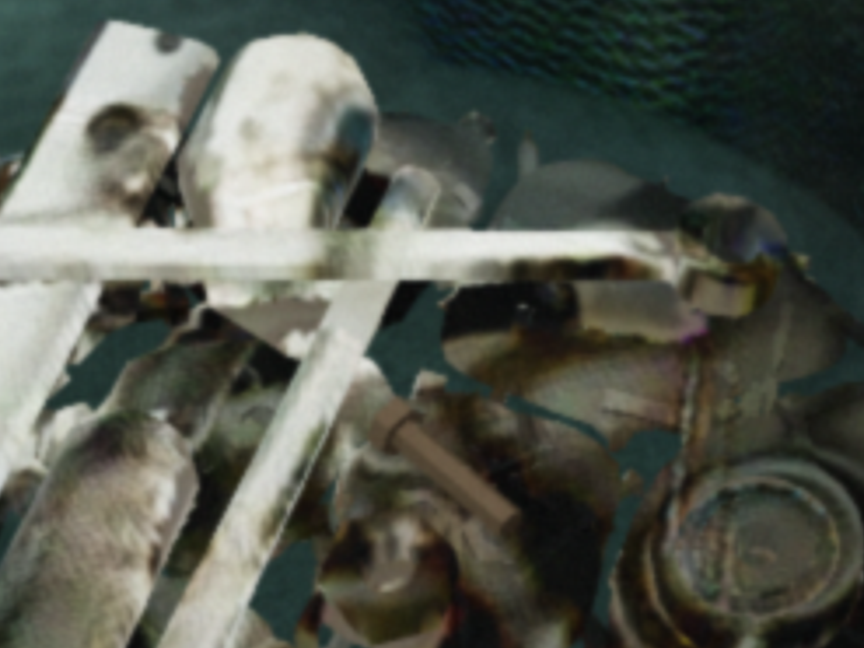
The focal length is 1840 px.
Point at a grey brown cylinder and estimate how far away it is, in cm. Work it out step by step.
Position in the image: (113, 502)
Edge pixels: (7, 555), (136, 619)
Size in the image = sqrt((136 - 7)^2 + (619 - 555)^2) = 144 px
Physical size: about 2.1 cm
Depth = focal length * physical size / size in the image = 1840 * 2.1 / 144 = 26.8 cm
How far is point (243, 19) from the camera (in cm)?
32.7
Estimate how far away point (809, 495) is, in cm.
29.4
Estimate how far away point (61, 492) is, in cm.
28.0
